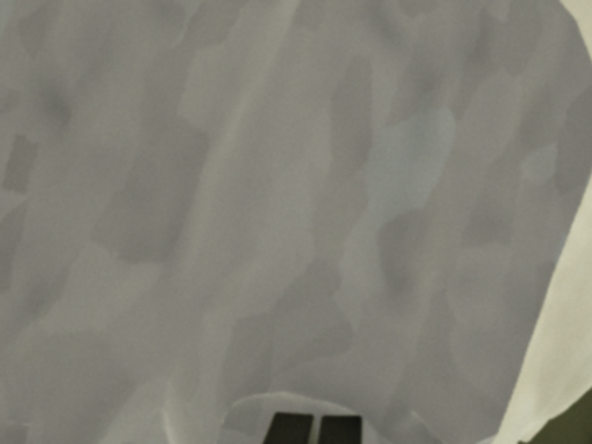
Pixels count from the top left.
[request] What depth would a depth sensor at the camera report for the point at [417, 161] in centimeters?
[reply] 6.3 centimeters
[request] What is the depth value of the point at [491, 248] in centimeters?
[reply] 5.7 centimeters
[request] Work out how far the point at [21, 84] is from the camera's viewpoint. Answer in centimeters.
[reply] 5.8 centimeters
[request] I want to know how far the point at [381, 229] is from the camera. Answer in centimeters.
[reply] 6.2 centimeters
[request] How far does the camera sit from the point at [224, 297] in centimeters?
[reply] 5.2 centimeters
[request] Estimate the distance from the camera to the point at [357, 403]. Answer in centimeters.
[reply] 6.3 centimeters
[request] I'm checking: the point at [294, 214] further than 7.5 centimeters from the camera?
[reply] no
